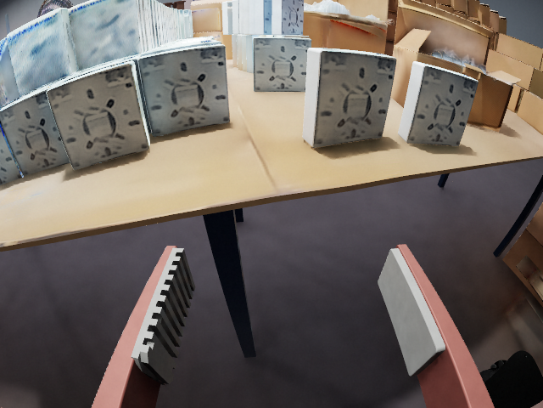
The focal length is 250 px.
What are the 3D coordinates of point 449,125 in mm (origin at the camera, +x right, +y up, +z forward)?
(198, 87, 222)

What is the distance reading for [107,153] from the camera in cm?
20.2

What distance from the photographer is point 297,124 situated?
25.9 centimetres

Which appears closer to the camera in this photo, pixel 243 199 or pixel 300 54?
pixel 243 199

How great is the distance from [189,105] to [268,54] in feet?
0.551

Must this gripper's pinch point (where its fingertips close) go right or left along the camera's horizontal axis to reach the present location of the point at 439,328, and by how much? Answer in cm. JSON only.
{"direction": "right", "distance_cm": 3.8}

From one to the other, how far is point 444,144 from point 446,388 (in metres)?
0.277

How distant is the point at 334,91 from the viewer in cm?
18.7

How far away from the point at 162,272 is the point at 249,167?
13.2 centimetres

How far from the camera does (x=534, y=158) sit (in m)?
0.258

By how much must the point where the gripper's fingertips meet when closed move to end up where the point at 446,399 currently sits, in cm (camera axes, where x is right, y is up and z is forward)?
(3.8, -2.7, -4.6)

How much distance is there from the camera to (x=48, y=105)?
0.164 meters

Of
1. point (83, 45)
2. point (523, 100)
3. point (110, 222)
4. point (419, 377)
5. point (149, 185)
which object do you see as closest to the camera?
point (419, 377)

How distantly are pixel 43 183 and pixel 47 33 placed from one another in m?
0.174

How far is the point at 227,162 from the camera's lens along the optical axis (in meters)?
0.198

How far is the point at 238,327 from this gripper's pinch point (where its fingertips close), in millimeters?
557

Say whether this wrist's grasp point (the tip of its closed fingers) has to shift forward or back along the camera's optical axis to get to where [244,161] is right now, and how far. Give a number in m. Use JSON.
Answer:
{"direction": "forward", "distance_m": 0.115}

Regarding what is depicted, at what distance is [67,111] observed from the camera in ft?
0.529

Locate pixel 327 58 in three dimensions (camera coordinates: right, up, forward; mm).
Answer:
(43, 111, 166)

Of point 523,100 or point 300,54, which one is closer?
point 300,54

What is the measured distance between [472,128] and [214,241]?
0.447m

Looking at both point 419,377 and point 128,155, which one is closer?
point 419,377

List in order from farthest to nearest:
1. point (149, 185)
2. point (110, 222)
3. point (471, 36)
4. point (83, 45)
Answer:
1. point (471, 36)
2. point (83, 45)
3. point (149, 185)
4. point (110, 222)

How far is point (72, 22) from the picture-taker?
17.4cm

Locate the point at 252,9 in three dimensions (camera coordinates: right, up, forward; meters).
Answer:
(-0.037, 0.372, 0.383)

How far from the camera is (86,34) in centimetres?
19.2

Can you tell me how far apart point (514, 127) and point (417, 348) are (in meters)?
0.653
